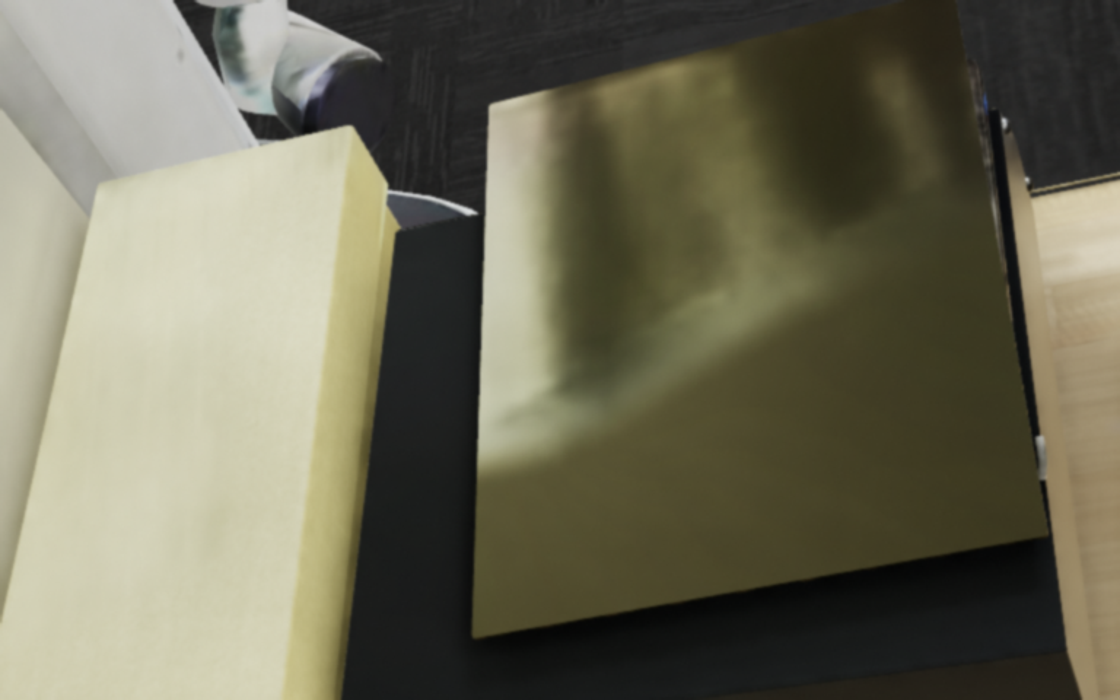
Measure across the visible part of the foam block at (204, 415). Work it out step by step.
True size ≈ 16.9 cm
Edge pixels: (51, 399), (361, 432)
Size in the image = √((361 - 51)² + (432 - 399)²) = 312 px
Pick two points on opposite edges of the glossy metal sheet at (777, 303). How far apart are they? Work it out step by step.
True size ≈ 24.5 cm
Edge pixels: (481, 357), (1001, 264)
Size in the image = √((1001 - 481)² + (357 - 264)²) = 528 px
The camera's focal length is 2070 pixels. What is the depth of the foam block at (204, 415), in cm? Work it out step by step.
Depth = focal length · true size / size in the image = 2070 · 16.9 / 312 = 112.1 cm
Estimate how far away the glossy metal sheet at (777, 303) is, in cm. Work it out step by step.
Depth = focal length · true size / size in the image = 2070 · 24.5 / 528 = 96.1 cm
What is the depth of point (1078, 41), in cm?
238.2
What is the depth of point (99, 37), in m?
1.341
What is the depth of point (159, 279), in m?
1.116
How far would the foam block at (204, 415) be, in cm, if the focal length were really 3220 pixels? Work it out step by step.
Depth = focal length · true size / size in the image = 3220 · 16.9 / 312 = 174.4 cm
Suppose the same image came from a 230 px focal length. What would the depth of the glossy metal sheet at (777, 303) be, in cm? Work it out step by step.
Depth = focal length · true size / size in the image = 230 · 24.5 / 528 = 10.7 cm
